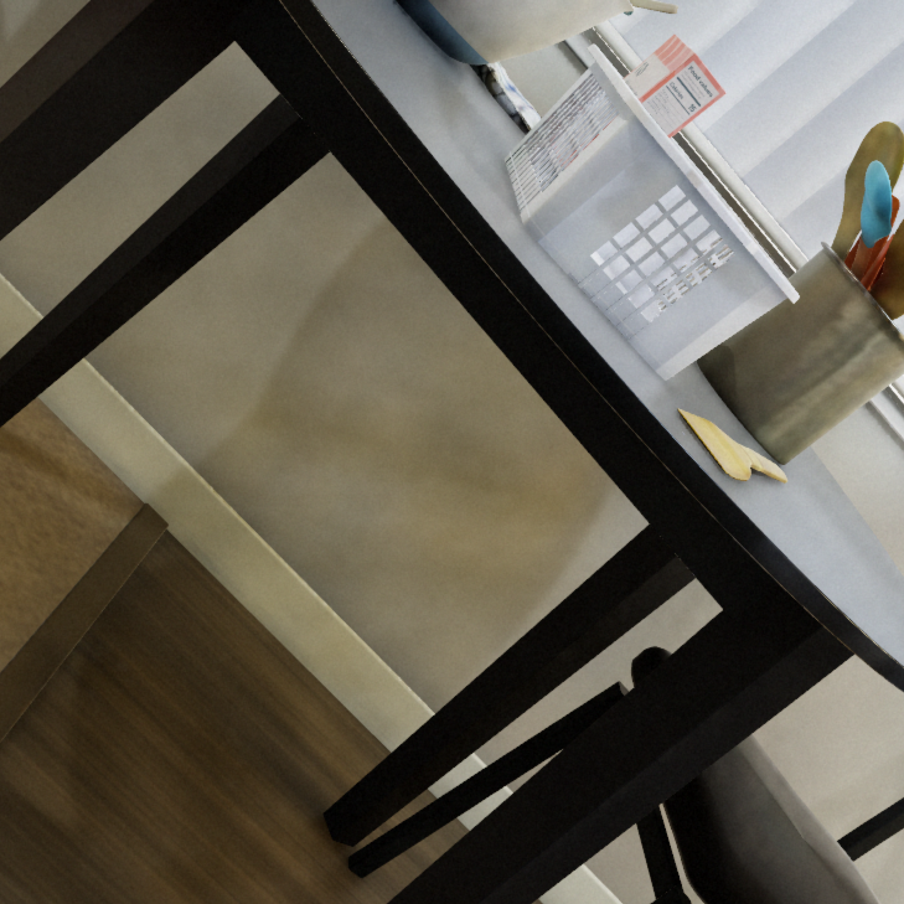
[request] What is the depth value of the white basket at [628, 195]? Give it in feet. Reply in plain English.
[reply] Approximately 3.6 feet.
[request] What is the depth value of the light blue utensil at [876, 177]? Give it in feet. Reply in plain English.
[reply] Approximately 4.3 feet.
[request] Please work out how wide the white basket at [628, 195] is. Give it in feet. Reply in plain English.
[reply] 0.4 feet, roughly.
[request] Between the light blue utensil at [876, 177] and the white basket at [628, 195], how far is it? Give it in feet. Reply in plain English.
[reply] About 1.0 feet, straight-line.
